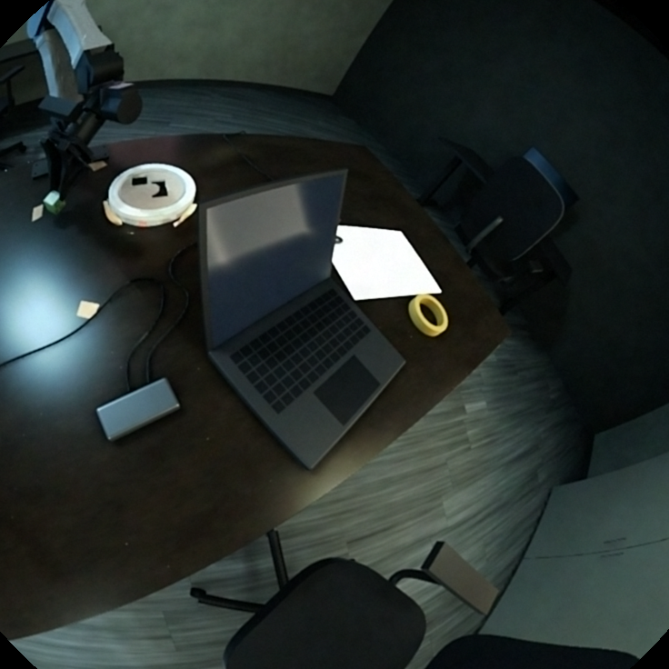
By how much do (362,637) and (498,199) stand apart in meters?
2.002

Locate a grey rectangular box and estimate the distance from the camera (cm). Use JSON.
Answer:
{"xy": [155, 396], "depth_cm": 34.3}

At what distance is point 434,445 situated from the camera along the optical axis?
145.8 centimetres

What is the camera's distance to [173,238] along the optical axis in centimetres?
48.2

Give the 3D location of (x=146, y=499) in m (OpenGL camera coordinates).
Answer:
(-0.234, -0.204, -0.290)

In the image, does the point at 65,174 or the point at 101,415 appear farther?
the point at 65,174

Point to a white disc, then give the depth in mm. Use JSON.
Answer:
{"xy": [128, 211], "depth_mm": 434}

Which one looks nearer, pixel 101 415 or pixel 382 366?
pixel 101 415

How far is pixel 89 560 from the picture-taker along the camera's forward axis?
211 millimetres

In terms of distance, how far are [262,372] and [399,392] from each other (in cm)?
26.0

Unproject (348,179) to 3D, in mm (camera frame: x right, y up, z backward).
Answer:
(43, 474, -851)

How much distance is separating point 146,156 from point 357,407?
2.383 ft

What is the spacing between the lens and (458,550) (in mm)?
1212

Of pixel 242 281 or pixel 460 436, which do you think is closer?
pixel 242 281

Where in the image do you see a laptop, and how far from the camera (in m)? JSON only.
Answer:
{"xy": [264, 238], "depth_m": 0.396}

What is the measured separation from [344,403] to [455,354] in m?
0.350

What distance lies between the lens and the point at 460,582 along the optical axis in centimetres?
44.9

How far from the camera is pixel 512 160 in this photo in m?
1.285

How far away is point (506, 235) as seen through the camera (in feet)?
4.894

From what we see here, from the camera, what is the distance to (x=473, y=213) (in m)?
1.642
